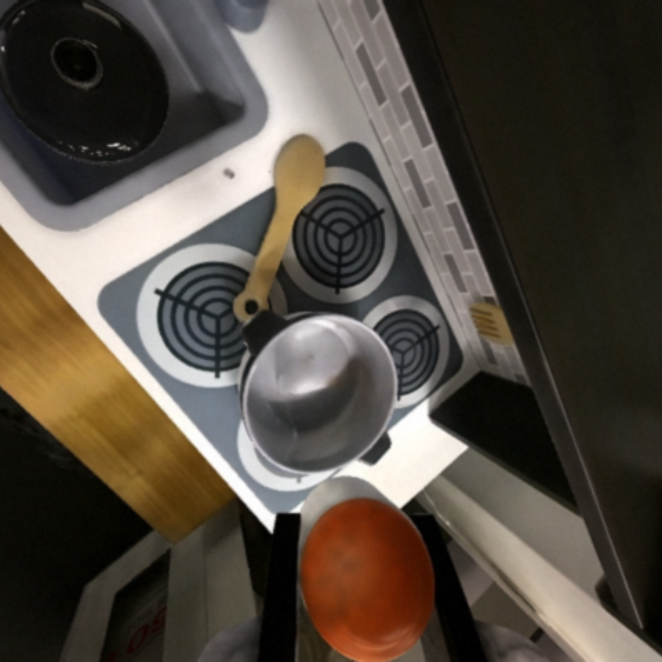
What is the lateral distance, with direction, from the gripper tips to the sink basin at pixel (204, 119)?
left: 0.114 m
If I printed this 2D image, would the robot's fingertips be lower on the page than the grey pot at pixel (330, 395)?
yes
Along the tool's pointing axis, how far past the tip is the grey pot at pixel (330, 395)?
0.208 m
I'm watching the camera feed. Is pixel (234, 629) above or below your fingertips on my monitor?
below
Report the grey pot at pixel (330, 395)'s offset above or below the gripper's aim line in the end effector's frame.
down: 0.071 m
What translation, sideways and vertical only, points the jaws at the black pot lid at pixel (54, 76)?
left: 0.211 m / up: 0.190 m
